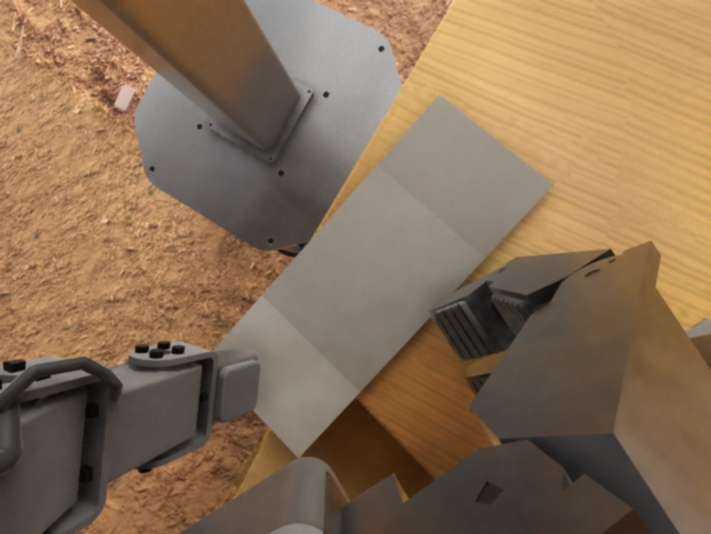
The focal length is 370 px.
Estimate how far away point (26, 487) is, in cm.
7.3
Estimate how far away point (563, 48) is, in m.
0.160
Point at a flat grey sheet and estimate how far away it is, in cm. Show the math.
Pixel: (465, 208)
Opposite edges: (323, 225), (425, 321)
Size in the image = sqrt((425 - 323)^2 + (321 - 225)^2) = 140 px
Real size: about 6.3 cm
Distance = focal length * real size / size in the image = 370 * 6.3 / 140 = 16.6 cm
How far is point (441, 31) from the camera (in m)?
0.170
